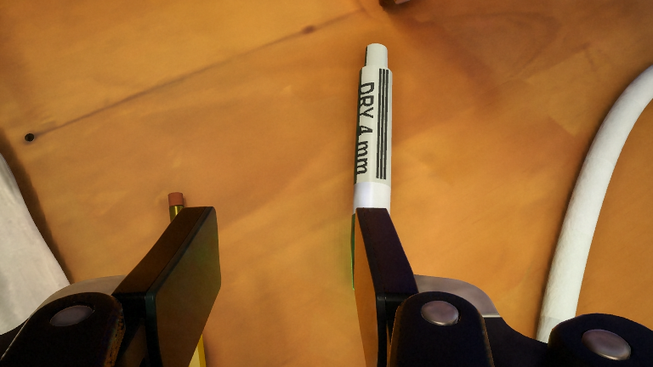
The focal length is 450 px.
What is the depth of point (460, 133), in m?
0.24
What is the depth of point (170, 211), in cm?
19.5
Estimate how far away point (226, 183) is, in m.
0.21
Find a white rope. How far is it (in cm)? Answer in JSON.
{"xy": [593, 191], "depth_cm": 22.5}
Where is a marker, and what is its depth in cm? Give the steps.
Position in the image: (377, 73)
Edges: (356, 128), (390, 129)
Size in the image = sqrt((390 - 356)^2 + (129 - 128)^2) = 34 px
True size ≈ 1.6 cm
Distance from the camera = focal length * true size / size in the image = 450 * 1.6 / 34 = 21.2 cm
